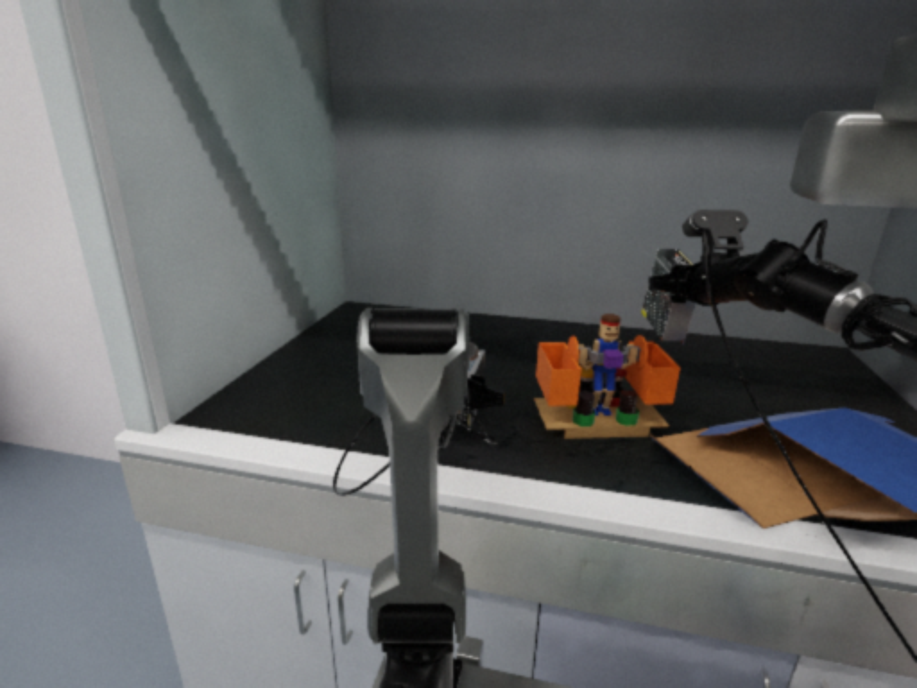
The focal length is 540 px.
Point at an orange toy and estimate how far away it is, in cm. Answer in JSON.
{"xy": [652, 387], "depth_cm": 91.4}
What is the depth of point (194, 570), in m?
1.009
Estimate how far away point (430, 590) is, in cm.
51.9
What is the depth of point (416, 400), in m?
0.446
